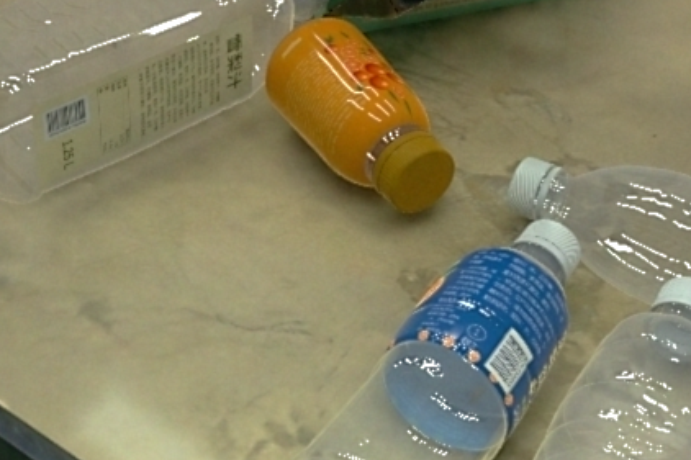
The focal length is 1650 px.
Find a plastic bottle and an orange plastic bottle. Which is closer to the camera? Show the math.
Plastic bottle: pixel (449, 385), depth ≈ 68.2 cm
Orange plastic bottle: pixel (325, 58), depth ≈ 87.3 cm
Depths: 68.2 < 87.3
Closer to the camera: plastic bottle
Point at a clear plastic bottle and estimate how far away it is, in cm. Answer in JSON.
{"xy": [641, 241], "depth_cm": 76.9}
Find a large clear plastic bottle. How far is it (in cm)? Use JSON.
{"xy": [28, 84], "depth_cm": 83.2}
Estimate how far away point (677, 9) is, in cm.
102.0
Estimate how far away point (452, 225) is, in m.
0.856
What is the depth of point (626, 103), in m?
0.940
